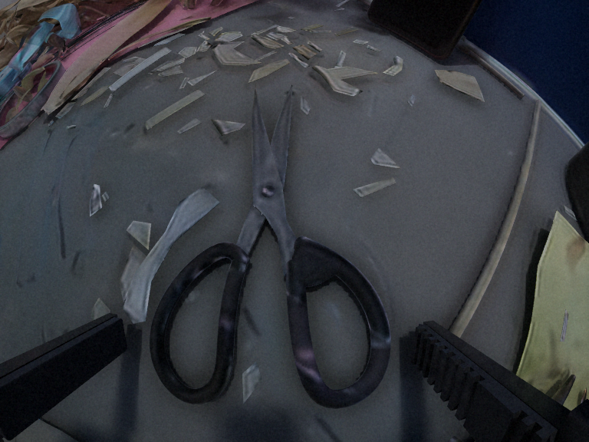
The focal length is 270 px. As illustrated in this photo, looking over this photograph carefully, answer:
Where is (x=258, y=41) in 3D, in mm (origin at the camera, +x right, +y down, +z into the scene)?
(-24, -120, 151)

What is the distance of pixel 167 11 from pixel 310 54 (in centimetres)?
19.0

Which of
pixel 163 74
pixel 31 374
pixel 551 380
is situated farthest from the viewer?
pixel 163 74

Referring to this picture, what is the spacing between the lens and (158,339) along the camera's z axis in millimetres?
75

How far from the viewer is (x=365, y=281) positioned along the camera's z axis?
83mm

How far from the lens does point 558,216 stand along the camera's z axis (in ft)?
0.280

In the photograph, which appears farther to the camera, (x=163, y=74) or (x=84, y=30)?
(x=84, y=30)

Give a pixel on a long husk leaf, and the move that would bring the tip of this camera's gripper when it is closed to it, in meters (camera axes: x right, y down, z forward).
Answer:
(79, 74), offset (-0.162, -0.153, 0.073)

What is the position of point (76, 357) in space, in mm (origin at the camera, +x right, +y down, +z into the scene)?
(-55, 35, 46)

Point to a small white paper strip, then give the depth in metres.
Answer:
(164, 51), 0.146 metres

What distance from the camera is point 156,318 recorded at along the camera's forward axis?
0.077 metres

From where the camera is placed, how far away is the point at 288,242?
90 mm

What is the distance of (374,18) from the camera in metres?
0.168

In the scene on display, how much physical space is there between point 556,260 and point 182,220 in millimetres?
164

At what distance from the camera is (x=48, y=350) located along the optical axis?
0.130ft

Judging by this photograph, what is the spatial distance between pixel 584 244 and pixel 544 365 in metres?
0.073

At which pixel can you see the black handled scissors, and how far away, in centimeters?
[270,176], 10.1 centimeters

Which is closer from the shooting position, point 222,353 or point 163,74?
point 222,353

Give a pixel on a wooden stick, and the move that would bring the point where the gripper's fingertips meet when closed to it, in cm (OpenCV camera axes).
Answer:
[495,257], offset (9.1, -2.2, 1.6)

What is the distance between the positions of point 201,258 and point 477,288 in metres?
0.101

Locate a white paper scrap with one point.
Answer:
[180,225]

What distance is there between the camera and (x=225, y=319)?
0.078 metres
